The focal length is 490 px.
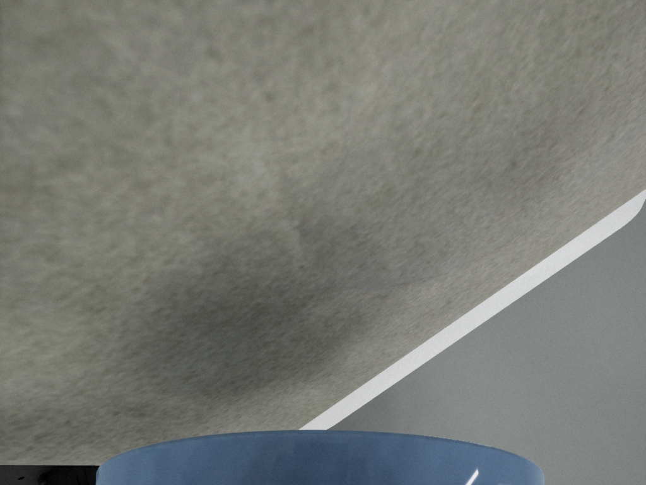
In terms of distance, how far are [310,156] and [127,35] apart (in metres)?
0.082

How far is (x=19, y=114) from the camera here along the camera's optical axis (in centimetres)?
12.5

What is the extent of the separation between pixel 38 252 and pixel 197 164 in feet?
0.192

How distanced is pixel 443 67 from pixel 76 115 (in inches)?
5.16

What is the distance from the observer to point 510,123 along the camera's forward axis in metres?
0.246

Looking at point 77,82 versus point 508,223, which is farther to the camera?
point 508,223

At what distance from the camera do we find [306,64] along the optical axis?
15.8 cm

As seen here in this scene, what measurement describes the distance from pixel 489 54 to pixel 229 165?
113 millimetres

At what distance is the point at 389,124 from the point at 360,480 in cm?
13.1

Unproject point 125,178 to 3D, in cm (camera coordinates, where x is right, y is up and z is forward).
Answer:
(-6.2, 2.0, 15.6)

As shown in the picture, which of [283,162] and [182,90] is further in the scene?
[283,162]

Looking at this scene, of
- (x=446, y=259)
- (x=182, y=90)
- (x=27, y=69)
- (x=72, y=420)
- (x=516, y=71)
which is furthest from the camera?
(x=446, y=259)

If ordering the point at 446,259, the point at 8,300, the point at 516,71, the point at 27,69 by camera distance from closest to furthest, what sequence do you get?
the point at 27,69, the point at 8,300, the point at 516,71, the point at 446,259

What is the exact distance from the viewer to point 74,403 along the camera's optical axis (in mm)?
237

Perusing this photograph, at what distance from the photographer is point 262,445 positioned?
154mm

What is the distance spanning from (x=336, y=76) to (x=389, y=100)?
0.031 meters

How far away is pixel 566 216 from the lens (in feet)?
1.282

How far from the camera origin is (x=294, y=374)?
13.85 inches

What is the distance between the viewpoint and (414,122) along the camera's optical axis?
0.680 ft

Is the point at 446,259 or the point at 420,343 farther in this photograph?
the point at 420,343

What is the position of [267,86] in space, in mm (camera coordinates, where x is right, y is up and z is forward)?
(-18, 49, 157)

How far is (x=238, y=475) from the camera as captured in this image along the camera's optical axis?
15.3 cm

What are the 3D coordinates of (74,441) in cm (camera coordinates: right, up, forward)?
(-13.3, -10.7, 26.5)
